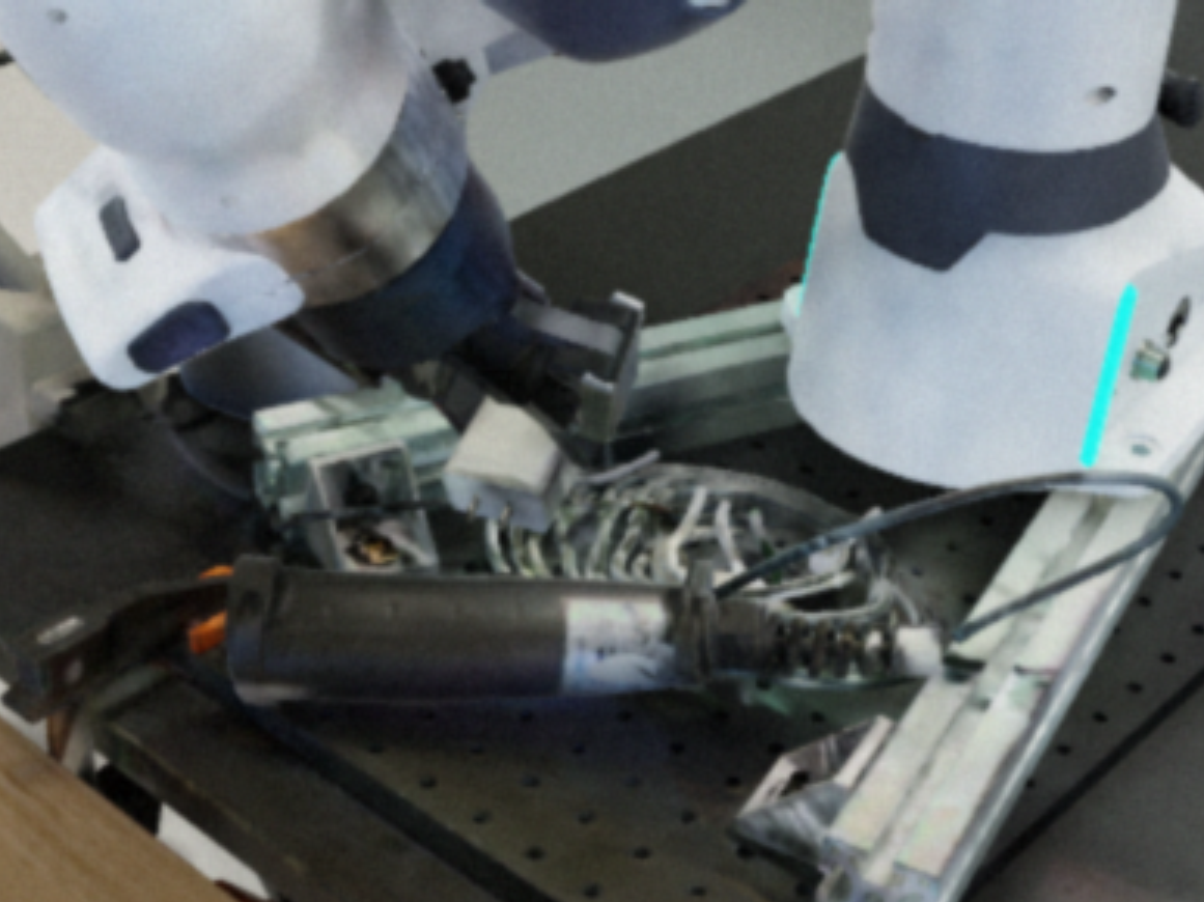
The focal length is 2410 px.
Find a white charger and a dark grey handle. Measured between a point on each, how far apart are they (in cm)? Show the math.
White charger: pixel (524, 489), depth ≈ 84.6 cm
Dark grey handle: pixel (278, 604), depth ≈ 84.8 cm
Gap across the image ≈ 9.5 cm
Depth gap = 84.8 − 84.6 = 0.2 cm
Total distance = √(gap across the image² + depth gap²) = √(9.5² + 0.2²) = 9.5 cm
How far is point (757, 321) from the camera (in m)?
1.038
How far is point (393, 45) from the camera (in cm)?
66.5
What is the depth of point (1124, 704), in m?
0.904
